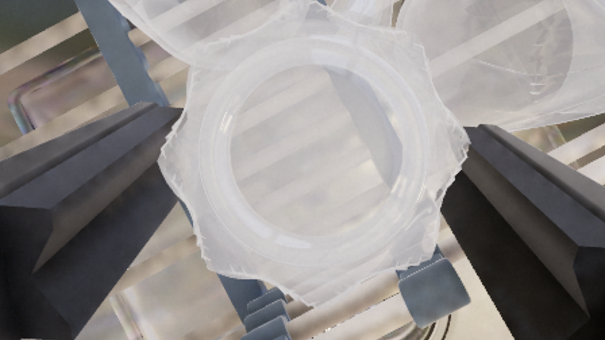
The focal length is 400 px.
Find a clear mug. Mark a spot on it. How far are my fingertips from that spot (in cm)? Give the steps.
Where the fingertips would meet: pixel (314, 145), depth ~ 11.1 cm
Clear mug: pixel (269, 174), depth ~ 7.7 cm
Ahead = object depth - fingertip depth = 7.7 - 11.1 = -3.4 cm
Right of the fingertips ~ -1.0 cm
Down from the fingertips ~ 0.5 cm
Distance = sqrt(ahead**2 + right**2 + down**2) = sqrt((-3.4)**2 + (-1.0)**2 + 0.5**2) = 3.6 cm
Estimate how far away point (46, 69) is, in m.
0.283
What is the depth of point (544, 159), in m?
0.076
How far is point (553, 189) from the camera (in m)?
0.065
